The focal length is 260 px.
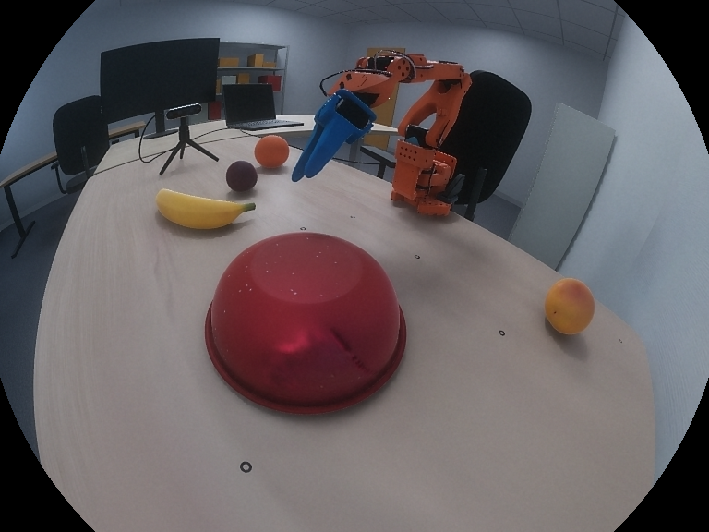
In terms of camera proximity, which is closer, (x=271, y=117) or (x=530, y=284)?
(x=530, y=284)

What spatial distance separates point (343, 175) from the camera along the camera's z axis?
1.659 feet

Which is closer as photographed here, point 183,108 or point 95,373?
point 95,373

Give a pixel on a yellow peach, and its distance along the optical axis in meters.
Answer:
(576, 317), 0.187 meters

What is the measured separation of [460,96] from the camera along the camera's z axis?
0.967 feet

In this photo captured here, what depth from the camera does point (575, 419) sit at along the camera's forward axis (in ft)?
0.441

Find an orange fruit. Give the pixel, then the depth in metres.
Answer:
(278, 151), 0.460 metres

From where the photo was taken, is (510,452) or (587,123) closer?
(510,452)

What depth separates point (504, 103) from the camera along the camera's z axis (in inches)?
26.93

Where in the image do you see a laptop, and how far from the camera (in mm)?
(247, 110), 1038 mm

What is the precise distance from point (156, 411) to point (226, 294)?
9.8cm

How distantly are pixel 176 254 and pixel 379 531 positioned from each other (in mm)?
305

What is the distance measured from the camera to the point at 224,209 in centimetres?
27.6

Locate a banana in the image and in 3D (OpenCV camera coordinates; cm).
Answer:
(181,210), at (-21.3, -6.9, 26.1)

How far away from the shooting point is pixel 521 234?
5.329 ft

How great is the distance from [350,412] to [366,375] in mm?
27

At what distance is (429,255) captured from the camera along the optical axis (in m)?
0.305

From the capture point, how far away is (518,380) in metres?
0.171

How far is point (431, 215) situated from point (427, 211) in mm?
27

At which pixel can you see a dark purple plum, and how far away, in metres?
(246, 179), 0.359 metres

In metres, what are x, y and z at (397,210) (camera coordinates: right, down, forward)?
(0.069, -0.090, 0.400)

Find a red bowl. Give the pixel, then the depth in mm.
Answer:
(270, 309), 135 mm

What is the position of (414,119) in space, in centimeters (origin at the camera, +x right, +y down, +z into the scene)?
(8.8, -21.4, 32.5)
